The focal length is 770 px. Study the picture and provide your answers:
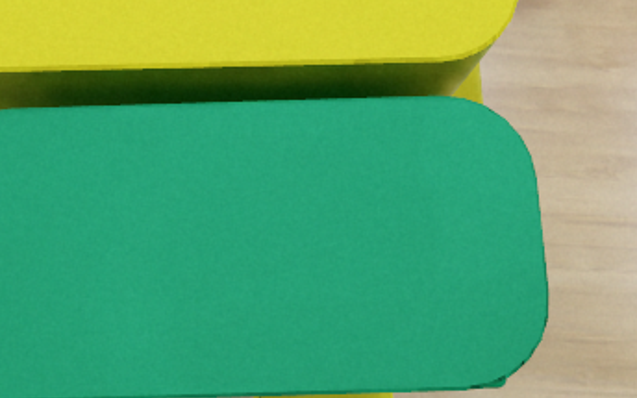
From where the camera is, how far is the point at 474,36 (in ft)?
0.255

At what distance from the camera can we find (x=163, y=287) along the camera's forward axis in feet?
0.235

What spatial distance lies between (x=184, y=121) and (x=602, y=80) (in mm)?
240

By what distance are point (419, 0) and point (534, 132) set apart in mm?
210

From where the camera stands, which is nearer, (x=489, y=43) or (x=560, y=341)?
(x=489, y=43)

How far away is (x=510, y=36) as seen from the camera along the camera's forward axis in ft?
0.928

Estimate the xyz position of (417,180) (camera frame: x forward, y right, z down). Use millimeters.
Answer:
(75, 9, -2)

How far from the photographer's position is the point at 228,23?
0.076m

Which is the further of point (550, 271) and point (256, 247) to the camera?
point (550, 271)

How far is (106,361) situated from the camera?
70 millimetres

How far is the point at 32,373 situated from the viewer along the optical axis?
0.069m

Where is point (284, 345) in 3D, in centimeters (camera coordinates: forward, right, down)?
(7.2, -0.3, 1.3)

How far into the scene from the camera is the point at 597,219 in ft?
0.898

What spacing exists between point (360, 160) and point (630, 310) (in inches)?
8.74

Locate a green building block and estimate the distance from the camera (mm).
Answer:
(165, 298), 71 mm

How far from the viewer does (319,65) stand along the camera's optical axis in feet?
0.253

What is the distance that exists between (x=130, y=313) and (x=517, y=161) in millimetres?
39
